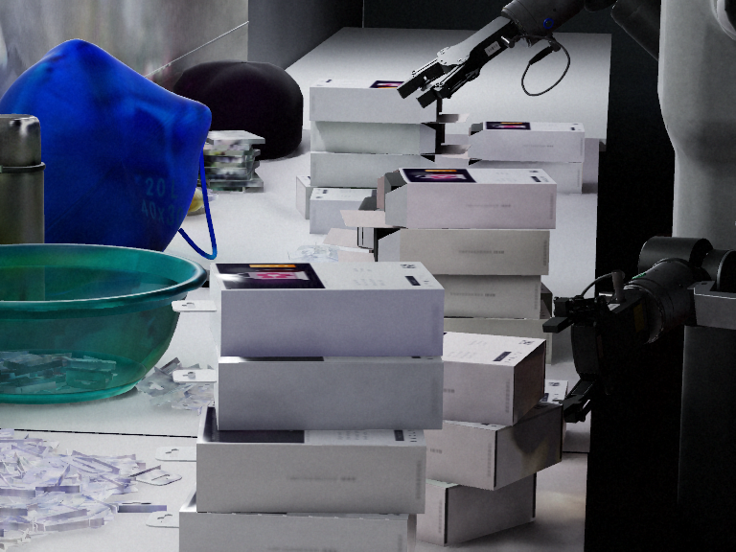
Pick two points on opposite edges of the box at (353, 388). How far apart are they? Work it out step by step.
Physical span ~ 16.4 cm
Opposite edges: (213, 385), (442, 390)
Span in pixels = sqrt((442 - 213)**2 + (390 - 385)**2) = 229 px
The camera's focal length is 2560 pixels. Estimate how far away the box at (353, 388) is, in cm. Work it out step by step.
Distance = focal length * physical span / span in pixels = 2560 * 16.4 / 229 = 183.3 cm
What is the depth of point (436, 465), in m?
2.090
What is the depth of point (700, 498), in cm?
258.7
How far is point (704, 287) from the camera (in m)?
2.320
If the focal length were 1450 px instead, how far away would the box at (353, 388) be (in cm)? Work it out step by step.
Distance = focal length * physical span / span in pixels = 1450 * 16.4 / 229 = 103.8 cm
